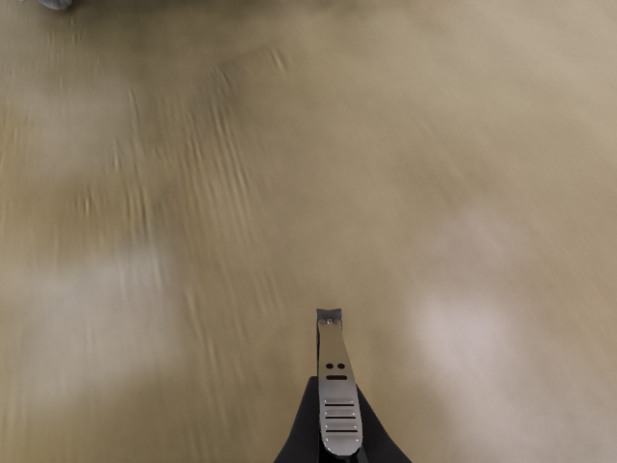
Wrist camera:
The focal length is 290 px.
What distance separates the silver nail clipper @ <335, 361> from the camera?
8.9cm
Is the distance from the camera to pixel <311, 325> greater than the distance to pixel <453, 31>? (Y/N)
N
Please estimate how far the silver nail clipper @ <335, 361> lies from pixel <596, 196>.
21.9cm
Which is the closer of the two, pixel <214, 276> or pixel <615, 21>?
pixel <214, 276>
